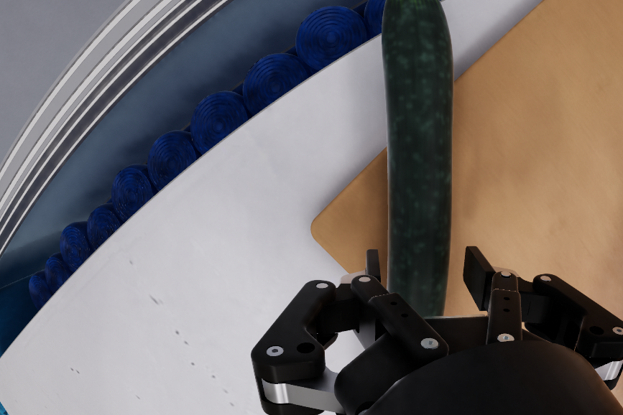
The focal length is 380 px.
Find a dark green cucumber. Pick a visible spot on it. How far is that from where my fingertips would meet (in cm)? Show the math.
Where the fingertips would meet: pixel (420, 262), depth ~ 21.3 cm
Dark green cucumber: pixel (422, 21), depth ~ 17.9 cm
Ahead = object depth - fingertip depth = 17.9 - 21.3 = -3.4 cm
Right of the fingertips ~ -0.1 cm
Down from the fingertips ~ -12.9 cm
Total distance = sqrt(ahead**2 + right**2 + down**2) = sqrt((-3.4)**2 + (-0.1)**2 + (-12.9)**2) = 13.3 cm
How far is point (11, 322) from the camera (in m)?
0.52
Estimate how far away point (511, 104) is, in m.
0.22
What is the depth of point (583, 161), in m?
0.22
